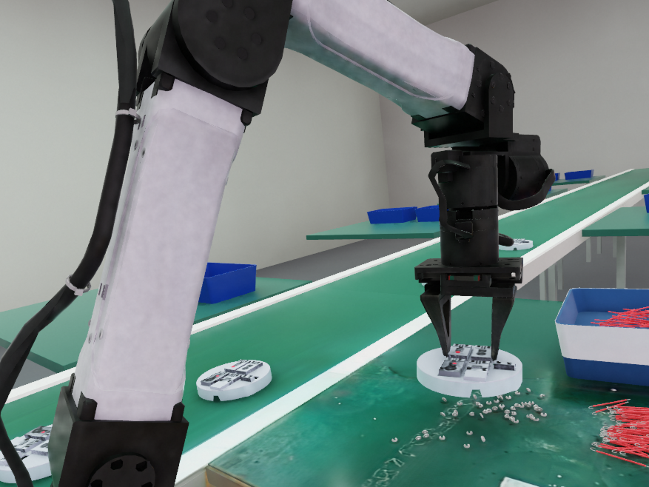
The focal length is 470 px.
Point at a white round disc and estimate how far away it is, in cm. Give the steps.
Position in the image: (456, 370)
Edges: (416, 370), (522, 370)
Apparent size = 522 - 416 = 106 px
Physical size ≈ 10.2 cm
Distance from the camera = focal length · physical size / apparent size = 470 · 10.2 / 106 = 45.2 cm
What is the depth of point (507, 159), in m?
0.464
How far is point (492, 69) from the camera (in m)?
0.413
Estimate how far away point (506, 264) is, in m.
0.450
